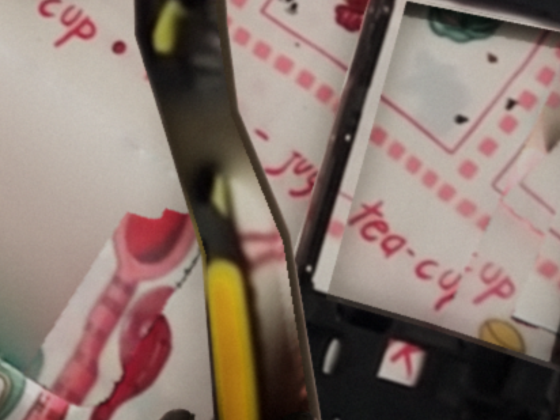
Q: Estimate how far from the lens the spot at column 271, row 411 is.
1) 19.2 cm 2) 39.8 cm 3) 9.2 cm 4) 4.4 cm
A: 3
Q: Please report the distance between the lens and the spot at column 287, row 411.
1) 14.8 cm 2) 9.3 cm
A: 2
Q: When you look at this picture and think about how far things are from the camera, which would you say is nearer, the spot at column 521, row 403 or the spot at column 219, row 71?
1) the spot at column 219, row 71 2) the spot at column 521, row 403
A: 1
